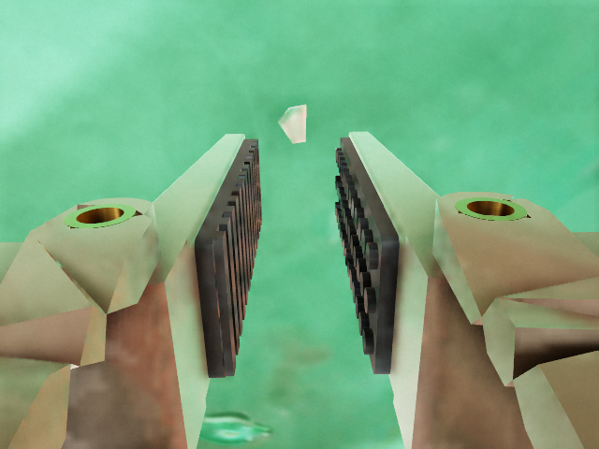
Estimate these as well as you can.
distance camera the point at (435, 334)
a. 3.0 centimetres
b. 4.2 centimetres
b
The small white scrap at (294, 115) or the point at (194, 306), which one's closer?
a. the small white scrap at (294, 115)
b. the point at (194, 306)
b
Roughly how far is the small white scrap at (294, 115) from the point at (99, 407) in the actual scene?
a. 10.1 centimetres
b. 6.3 centimetres
a
